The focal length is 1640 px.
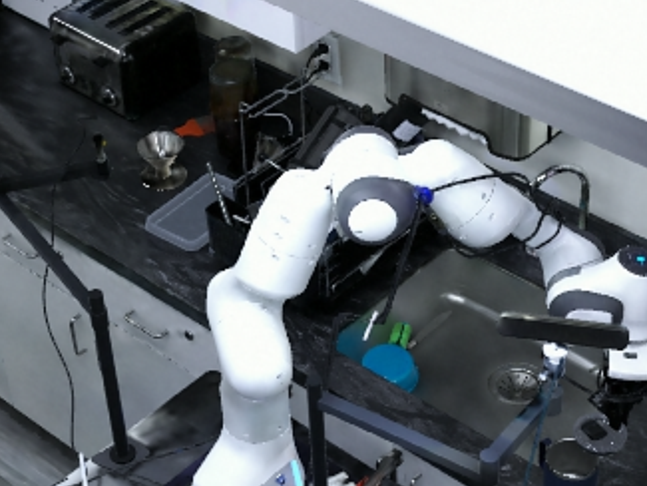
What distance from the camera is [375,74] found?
3455 millimetres

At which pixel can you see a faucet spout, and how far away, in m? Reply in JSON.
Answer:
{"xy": [558, 168], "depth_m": 3.018}

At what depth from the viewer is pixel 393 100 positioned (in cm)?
314.3

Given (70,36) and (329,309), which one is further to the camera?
(70,36)

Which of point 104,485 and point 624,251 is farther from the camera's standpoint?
point 104,485

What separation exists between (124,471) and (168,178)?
841mm

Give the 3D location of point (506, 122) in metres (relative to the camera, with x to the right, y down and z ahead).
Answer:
(0.328, -0.216, 2.957)

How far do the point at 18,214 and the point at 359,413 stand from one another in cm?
92.8

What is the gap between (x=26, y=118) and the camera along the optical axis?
3743 millimetres

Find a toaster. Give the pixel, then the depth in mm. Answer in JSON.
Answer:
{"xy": [122, 34], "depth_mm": 3646}

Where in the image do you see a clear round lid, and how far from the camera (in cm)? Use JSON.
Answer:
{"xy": [594, 429], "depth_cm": 272.2}

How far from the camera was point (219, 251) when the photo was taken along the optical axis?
3230mm

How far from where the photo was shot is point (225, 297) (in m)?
2.54

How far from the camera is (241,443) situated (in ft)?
8.71

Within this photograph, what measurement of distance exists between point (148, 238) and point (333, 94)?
1.745 ft

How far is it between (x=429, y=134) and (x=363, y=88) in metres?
0.18

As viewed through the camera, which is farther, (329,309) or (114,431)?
(329,309)

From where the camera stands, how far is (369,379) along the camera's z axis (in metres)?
3.04

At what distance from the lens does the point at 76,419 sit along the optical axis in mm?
3881

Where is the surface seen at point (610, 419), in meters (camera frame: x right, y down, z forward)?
(0.465, 0.286, 2.679)
